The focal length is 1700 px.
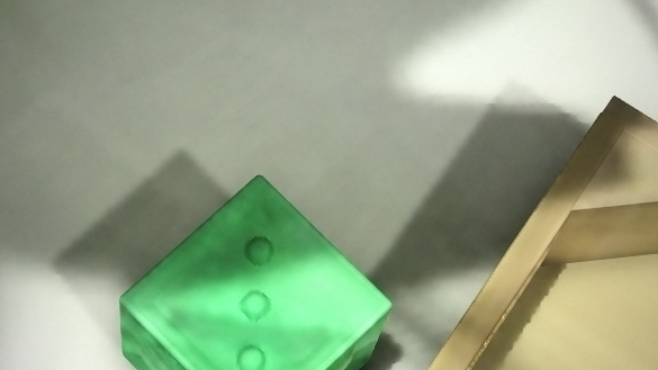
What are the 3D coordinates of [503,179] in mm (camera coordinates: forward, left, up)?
(540, -55, 2)

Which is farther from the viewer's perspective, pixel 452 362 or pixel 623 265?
pixel 623 265

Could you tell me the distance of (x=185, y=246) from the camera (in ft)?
1.523

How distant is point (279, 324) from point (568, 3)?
0.172 m

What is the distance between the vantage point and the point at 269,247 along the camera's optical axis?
0.466 meters

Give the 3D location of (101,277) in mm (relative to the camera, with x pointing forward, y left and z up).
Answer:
(516, 69, -28)

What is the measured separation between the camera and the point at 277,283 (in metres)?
0.465

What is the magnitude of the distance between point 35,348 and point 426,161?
0.136 meters

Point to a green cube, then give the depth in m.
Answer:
(262, 300), 0.460 m

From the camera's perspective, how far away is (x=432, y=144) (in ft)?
1.778

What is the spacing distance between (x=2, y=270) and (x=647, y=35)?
224 mm

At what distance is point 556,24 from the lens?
1.846ft

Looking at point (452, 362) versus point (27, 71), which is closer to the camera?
point (452, 362)

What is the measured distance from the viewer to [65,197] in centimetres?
52.4

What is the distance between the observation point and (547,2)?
1.855 ft

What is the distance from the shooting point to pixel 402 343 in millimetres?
516

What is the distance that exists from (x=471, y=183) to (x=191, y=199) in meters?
0.089
